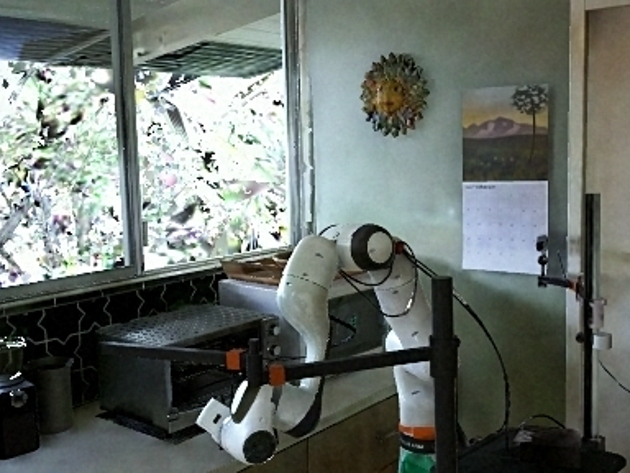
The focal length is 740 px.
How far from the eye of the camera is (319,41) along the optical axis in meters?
2.878

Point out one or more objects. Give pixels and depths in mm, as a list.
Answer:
- coffee grinder [2, 404]: 1812 mm
- brown wooden tray [256, 270]: 2599 mm

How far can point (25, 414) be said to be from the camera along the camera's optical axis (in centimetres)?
185.0

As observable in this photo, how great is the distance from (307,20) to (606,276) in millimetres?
1477

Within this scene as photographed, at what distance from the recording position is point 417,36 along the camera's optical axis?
8.512 ft

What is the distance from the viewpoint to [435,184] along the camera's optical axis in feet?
8.588

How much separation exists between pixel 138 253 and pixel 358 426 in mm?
890

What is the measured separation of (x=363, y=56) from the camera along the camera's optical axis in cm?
275.2

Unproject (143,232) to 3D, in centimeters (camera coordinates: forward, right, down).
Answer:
(242.7, -55.8, -1.3)

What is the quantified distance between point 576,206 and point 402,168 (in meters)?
0.658

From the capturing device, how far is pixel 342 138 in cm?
286.1

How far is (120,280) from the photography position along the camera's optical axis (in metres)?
2.357

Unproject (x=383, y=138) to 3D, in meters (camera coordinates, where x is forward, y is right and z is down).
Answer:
(2.738, 0.251, -0.360)

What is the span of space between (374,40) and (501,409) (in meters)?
1.389

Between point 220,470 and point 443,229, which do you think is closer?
point 220,470

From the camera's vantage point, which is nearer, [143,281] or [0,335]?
[0,335]

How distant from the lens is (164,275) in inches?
96.79

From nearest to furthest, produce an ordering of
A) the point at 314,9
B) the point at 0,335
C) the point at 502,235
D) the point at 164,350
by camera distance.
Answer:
the point at 164,350 → the point at 0,335 → the point at 502,235 → the point at 314,9
